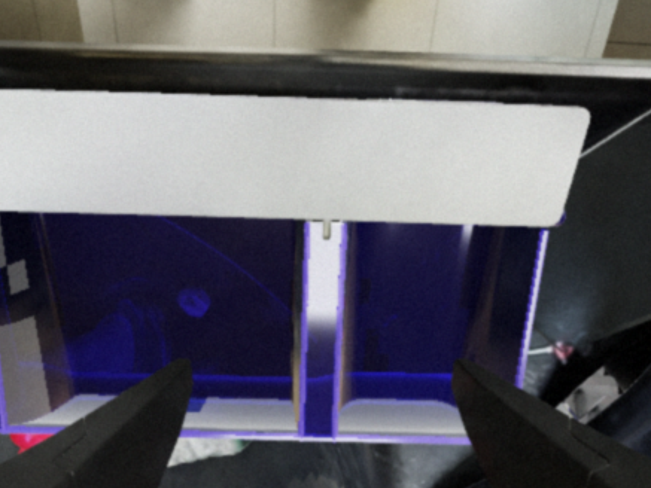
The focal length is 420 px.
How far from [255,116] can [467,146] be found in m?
0.059

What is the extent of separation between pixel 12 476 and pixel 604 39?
119.4cm

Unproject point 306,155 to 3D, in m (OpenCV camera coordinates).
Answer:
(-0.006, -0.026, 0.118)

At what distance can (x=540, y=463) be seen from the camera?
0.298ft

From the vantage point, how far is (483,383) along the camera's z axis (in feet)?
0.369

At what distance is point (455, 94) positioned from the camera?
139 millimetres

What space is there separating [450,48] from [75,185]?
0.975m

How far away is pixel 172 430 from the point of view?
0.371 ft

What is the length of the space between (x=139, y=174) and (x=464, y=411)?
0.371 feet

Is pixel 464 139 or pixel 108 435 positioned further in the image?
pixel 464 139

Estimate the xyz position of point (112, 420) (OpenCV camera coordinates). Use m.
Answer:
(-0.045, 0.036, 0.091)

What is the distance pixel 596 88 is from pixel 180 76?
13.8 centimetres

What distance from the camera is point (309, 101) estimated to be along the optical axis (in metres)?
0.110

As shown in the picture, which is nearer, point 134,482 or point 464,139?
point 134,482

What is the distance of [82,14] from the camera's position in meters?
0.860

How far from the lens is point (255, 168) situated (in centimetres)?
11.9

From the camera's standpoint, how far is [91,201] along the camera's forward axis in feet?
0.403

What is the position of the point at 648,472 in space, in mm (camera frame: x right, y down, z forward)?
(54, 38, 78)

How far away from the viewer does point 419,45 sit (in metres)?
0.918

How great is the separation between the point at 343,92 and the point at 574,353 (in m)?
0.165
